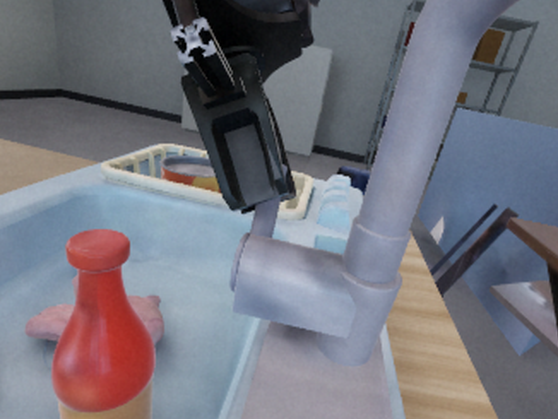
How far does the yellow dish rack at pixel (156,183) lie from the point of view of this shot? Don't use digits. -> two hundred ninety-four millimetres
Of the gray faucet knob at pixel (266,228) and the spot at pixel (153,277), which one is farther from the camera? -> the spot at pixel (153,277)
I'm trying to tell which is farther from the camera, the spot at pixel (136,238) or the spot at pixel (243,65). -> the spot at pixel (136,238)
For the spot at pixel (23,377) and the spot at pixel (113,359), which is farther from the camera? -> the spot at pixel (23,377)
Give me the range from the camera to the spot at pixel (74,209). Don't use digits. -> two hundred seventy-nine millimetres
